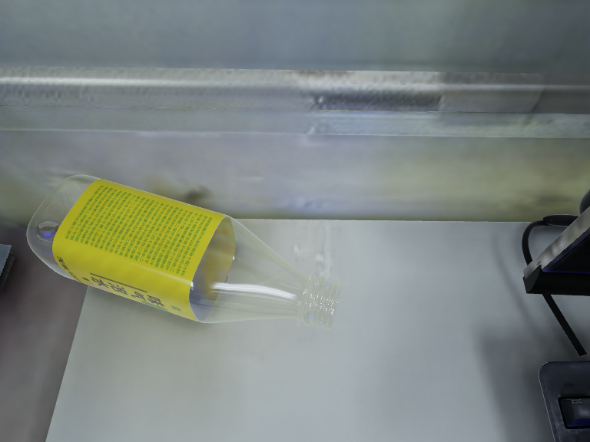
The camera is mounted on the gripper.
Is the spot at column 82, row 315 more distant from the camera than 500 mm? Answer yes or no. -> No.
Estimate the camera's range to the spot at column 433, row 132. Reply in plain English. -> Around 240 mm.
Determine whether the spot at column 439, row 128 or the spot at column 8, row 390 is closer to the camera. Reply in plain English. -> Going with the spot at column 439, row 128.
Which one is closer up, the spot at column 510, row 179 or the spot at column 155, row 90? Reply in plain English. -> The spot at column 155, row 90 is nearer the lens.
